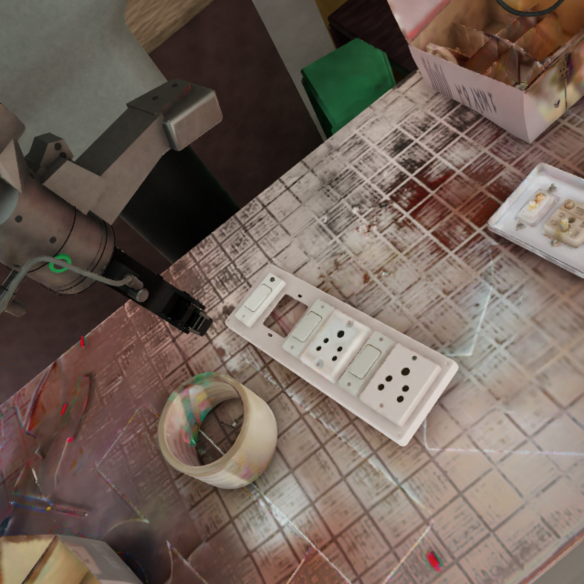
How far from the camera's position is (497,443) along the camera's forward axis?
0.45 m

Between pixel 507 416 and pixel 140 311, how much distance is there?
0.41 metres

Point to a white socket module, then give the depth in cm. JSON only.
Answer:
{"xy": [334, 355], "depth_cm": 51.5}

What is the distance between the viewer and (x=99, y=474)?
0.59m

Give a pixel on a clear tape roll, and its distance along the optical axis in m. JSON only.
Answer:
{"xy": [183, 453], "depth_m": 0.528}

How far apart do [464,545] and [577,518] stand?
80 mm

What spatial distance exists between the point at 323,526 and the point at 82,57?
1.536 ft

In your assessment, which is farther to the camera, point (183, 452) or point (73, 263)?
point (183, 452)

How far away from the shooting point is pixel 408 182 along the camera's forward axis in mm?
606

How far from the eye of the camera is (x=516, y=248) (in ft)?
1.72

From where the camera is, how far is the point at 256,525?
499 millimetres

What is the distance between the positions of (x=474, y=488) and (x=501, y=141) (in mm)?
335

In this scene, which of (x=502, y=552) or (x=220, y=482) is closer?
(x=502, y=552)

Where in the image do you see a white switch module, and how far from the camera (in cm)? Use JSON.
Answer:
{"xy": [301, 331], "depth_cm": 54.1}

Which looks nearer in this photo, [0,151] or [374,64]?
[0,151]

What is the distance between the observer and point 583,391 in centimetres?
44.7

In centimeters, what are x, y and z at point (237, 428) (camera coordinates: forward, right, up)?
(55.0, -5.1, -12.7)

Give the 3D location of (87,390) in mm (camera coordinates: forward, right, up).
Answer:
(646, -225, -108)

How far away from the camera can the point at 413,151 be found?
0.62 metres

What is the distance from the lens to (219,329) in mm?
613
